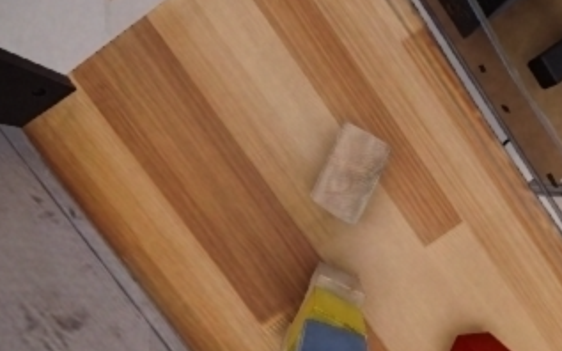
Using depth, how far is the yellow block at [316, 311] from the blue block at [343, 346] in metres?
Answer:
~0.021 metres
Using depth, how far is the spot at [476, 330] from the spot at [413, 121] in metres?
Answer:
~0.146 metres
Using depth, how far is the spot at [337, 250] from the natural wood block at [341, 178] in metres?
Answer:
~0.056 metres
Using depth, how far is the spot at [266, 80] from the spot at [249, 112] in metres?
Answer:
~0.023 metres
